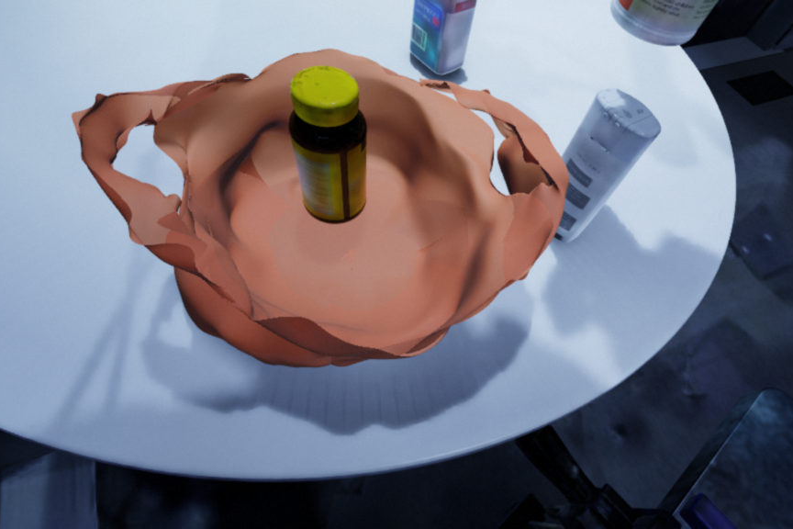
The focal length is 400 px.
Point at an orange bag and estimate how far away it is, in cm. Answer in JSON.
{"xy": [442, 230], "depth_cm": 30.8}
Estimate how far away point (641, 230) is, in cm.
36.5
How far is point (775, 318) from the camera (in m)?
1.613
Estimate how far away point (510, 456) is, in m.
1.238
